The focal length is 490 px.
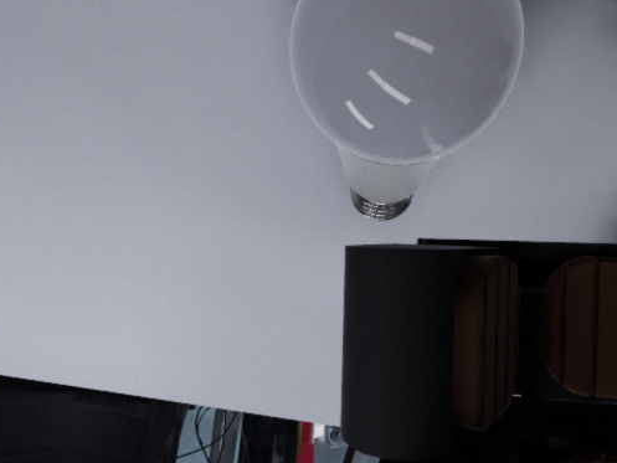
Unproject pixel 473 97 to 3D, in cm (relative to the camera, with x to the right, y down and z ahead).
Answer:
(3.8, -3.1, 11.1)

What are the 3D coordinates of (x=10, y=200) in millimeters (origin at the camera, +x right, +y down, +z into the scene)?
(-142, -15, 236)

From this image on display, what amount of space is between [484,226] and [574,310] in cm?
19.3

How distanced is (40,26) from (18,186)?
92 mm

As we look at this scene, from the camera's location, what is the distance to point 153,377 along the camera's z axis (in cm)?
42.9

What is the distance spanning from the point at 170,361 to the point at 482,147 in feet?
1.00

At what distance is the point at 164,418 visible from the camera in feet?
4.20

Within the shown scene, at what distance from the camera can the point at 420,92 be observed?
108mm

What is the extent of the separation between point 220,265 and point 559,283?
23.4 cm

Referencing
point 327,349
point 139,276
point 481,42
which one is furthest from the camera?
point 327,349

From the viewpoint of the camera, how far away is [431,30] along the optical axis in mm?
102

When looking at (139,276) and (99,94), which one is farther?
(139,276)

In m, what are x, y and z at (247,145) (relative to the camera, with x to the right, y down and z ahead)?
(-0.025, -0.036, 0.204)

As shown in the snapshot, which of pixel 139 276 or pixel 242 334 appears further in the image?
pixel 242 334

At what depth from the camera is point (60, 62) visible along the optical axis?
0.17 m

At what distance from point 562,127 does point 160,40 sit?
0.509 feet

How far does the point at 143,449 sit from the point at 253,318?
108.4 centimetres

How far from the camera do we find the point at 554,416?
0.07m

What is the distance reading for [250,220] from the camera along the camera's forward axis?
0.803 ft

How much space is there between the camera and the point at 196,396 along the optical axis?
46.9cm

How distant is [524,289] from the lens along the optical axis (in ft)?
0.23

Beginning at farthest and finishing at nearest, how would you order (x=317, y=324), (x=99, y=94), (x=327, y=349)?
(x=327, y=349) > (x=317, y=324) > (x=99, y=94)

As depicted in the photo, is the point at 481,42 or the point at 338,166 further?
the point at 338,166
